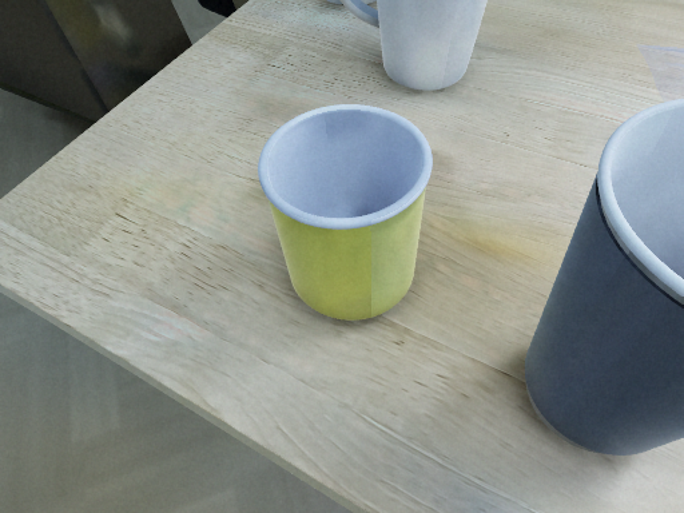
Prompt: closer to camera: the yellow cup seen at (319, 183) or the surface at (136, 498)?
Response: The yellow cup seen at (319, 183).

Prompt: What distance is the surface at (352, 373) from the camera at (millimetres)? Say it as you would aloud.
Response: Two hundred forty-six millimetres.

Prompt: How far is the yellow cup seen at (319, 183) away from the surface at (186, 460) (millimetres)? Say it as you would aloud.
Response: Eight hundred ten millimetres.

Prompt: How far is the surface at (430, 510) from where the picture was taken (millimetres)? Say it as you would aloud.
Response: Two hundred nine millimetres.

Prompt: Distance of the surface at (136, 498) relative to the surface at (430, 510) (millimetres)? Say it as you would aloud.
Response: Eight hundred thirty-nine millimetres.

